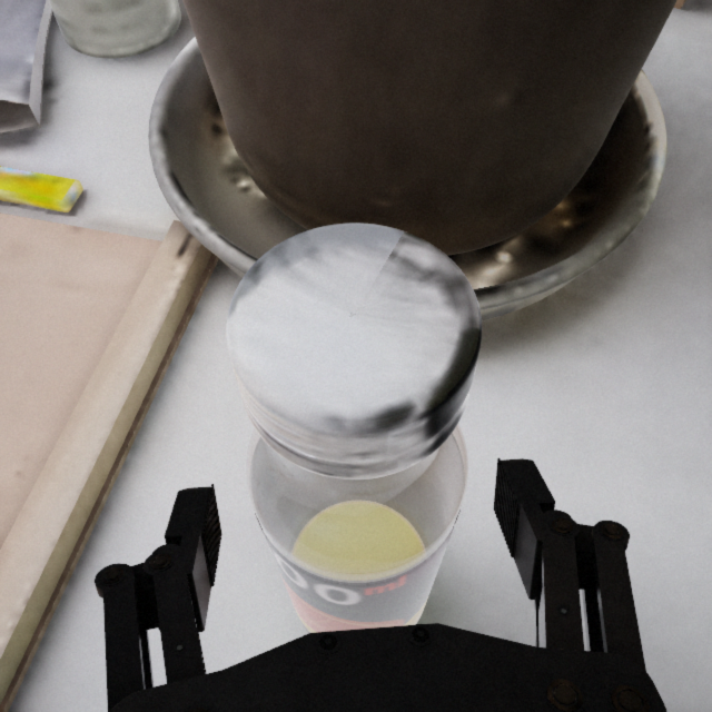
Which is further into the scene, the spot at (405, 193) or the small yellow block located at (38, 196)? Answer in JSON. -> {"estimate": "small yellow block located at (38, 196)"}
what is distance of the spot at (629, 602) to the camera
Measure in m. Round it. Answer in JSON. -> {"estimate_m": 0.13}
Estimate the camera's range to the spot at (250, 317). Measure in m. Round it. Answer in JSON. -> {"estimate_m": 0.11}
How much distance lies between the small yellow block located at (38, 196) and the spot at (638, 50), point to point (m)? Round it. Answer in JSON. -> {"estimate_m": 0.31}
Does the camera see the spot at (362, 349) from a shorter distance than the spot at (497, 286)? Answer in JSON. -> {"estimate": true}
Can you measure the spot at (629, 602) to the spot at (250, 317) (m)? Round it. Answer in JSON. -> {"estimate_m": 0.09}
How far from the camera would you say the spot at (638, 50) is (m)? Round it. Answer in JSON. -> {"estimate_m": 0.26}
